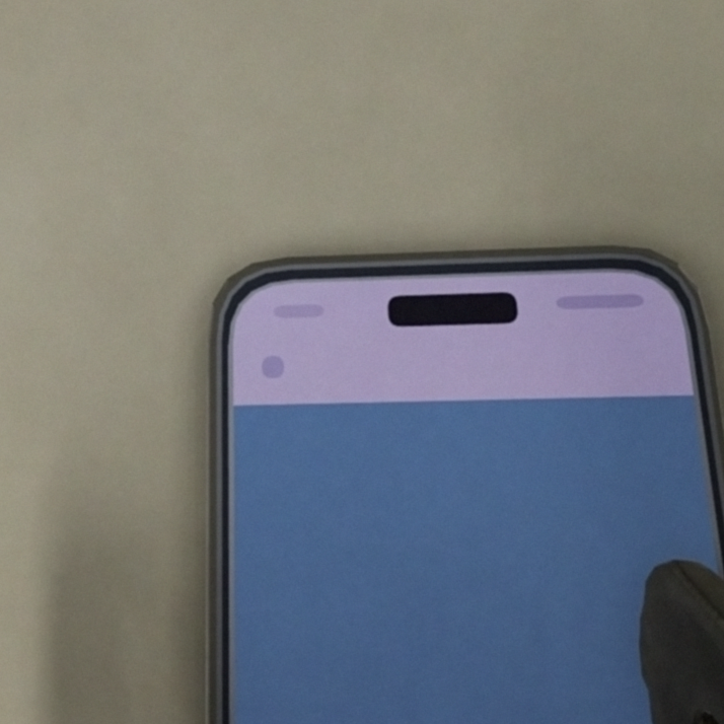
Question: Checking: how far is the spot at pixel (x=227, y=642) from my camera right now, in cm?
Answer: 12.5 centimeters

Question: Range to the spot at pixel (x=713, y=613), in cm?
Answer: 9.4 centimeters

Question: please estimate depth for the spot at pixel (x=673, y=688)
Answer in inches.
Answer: 4.0 inches

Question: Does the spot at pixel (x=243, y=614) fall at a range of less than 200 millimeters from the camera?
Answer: yes

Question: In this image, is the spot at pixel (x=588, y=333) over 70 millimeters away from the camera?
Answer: yes

